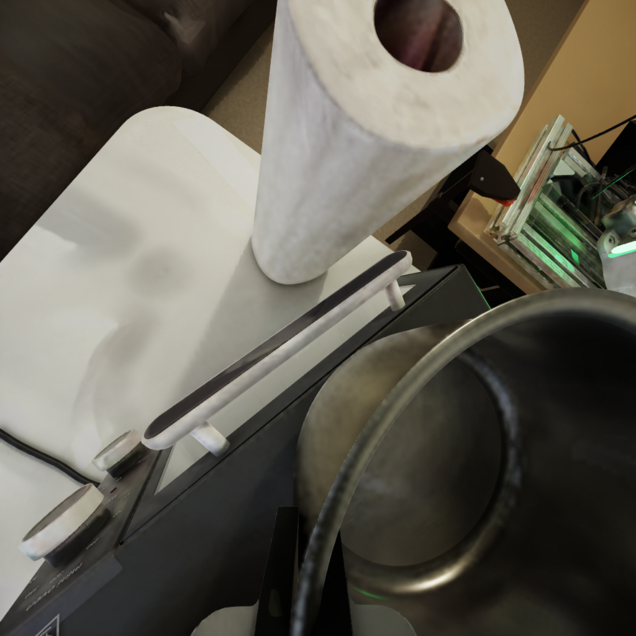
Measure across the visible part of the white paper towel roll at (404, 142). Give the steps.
Physical span ≈ 12.2 cm
Endpoints: (262, 142), (489, 142)
Span in pixels = 489 − 262 = 227 px
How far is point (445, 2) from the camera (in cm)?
11.9
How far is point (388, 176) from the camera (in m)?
0.126
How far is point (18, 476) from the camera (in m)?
0.283
